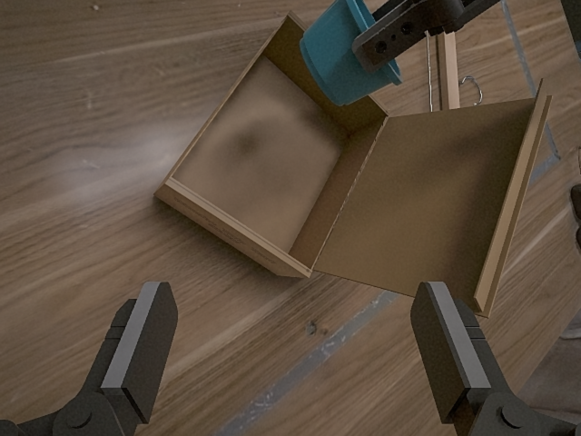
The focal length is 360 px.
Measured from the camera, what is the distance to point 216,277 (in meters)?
0.35

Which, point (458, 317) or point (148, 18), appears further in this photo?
point (148, 18)

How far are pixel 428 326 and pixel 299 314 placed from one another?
0.28 metres

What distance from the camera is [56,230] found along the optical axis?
0.947ft

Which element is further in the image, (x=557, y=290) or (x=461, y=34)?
(x=557, y=290)

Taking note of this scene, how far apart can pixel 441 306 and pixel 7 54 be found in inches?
14.25

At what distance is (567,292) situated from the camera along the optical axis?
2.130ft

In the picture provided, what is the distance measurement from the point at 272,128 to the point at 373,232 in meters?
0.17

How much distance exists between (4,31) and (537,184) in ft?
2.52

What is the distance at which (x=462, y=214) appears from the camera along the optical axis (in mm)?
267

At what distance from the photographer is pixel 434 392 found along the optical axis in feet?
0.36

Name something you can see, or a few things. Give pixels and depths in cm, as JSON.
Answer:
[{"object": "cardboard box", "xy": [447, 181], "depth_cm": 29.3}, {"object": "wooden bar", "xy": [447, 66], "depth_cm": 52.5}]

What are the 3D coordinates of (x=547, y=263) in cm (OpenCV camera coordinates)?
(45.4, 8.1, 62.8)

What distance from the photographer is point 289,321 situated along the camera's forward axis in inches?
14.91

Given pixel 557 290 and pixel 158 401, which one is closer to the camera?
pixel 158 401

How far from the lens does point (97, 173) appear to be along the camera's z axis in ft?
1.01

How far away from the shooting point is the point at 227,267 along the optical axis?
353 mm

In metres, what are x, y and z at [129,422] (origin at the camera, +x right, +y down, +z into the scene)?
(-0.043, 0.054, 0.095)
